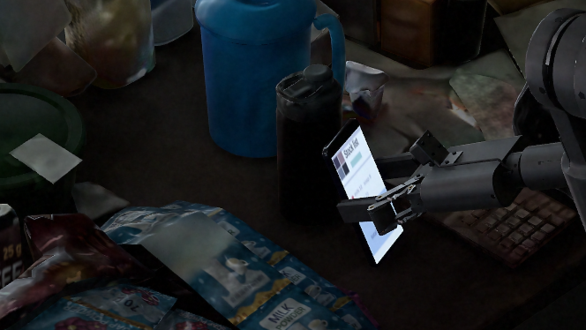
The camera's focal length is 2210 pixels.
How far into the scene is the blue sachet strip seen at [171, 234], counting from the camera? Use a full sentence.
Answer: The camera sees the blue sachet strip seen at [171, 234] at a depth of 2.37 m.
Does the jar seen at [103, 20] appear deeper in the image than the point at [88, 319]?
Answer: Yes.
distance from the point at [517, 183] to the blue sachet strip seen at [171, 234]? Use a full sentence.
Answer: The blue sachet strip seen at [171, 234] lies at a distance from the point at [517, 183] of about 0.38 m.
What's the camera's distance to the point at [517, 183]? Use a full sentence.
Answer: The z-distance from the camera to the point at [517, 183] is 2.29 m.
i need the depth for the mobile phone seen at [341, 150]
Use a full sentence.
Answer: The camera is separated from the mobile phone seen at [341, 150] by 2.39 m.
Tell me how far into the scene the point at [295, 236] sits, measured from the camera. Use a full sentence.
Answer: The camera is separated from the point at [295, 236] by 2.49 m.
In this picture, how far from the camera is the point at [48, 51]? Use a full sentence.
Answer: The camera sees the point at [48, 51] at a depth of 2.69 m.
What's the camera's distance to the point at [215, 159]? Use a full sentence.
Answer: Measured from the camera, the point at [215, 159] is 2.61 m away.
